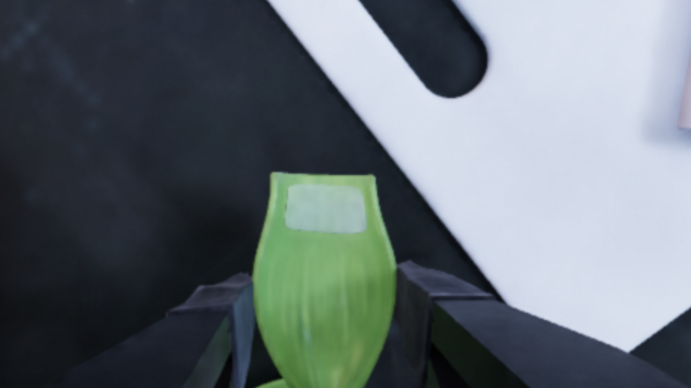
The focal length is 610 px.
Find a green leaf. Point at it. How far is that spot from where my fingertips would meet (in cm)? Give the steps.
Where the fingertips would meet: at (324, 276), depth ≈ 14.9 cm
Green leaf: at (341, 317), depth ≈ 15.0 cm
Ahead = object depth - fingertip depth = 15.0 - 14.9 = 0.1 cm
Right of the fingertips ≈ 0.4 cm
Down from the fingertips ≈ 1.0 cm
Straight-line distance = √(ahead² + right² + down²) = √(0.1² + 0.4² + 1.0²) = 1.1 cm
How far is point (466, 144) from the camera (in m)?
0.18
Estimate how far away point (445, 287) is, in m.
0.12
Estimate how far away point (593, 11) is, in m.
0.18
